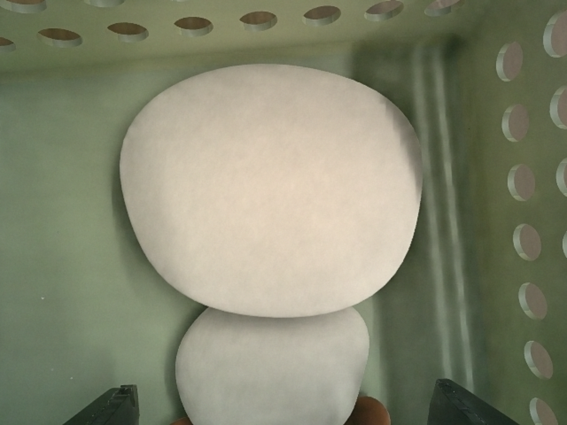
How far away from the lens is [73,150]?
111 millimetres

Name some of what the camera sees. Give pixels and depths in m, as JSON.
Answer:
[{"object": "white ornament", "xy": [295, 190], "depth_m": 0.095}]

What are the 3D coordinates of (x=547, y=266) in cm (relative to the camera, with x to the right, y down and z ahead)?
(6.1, 1.2, 9.3)

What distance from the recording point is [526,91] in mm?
93

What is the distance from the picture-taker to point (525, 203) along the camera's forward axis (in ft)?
0.320

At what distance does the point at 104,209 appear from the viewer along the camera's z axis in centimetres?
11.2

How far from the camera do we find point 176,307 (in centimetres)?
11.3

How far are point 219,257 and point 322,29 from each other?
62 millimetres

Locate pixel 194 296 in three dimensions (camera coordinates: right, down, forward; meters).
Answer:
(-0.020, 0.019, 0.090)

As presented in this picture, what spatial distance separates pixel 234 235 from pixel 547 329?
77mm

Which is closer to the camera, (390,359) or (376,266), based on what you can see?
(376,266)

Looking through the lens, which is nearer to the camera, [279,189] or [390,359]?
[279,189]

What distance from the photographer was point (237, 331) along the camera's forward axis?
100 millimetres

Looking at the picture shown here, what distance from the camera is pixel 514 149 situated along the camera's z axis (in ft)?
0.326

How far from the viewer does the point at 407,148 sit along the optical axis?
0.101 metres

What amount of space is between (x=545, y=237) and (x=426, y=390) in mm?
56

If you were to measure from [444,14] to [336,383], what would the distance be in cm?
9.6
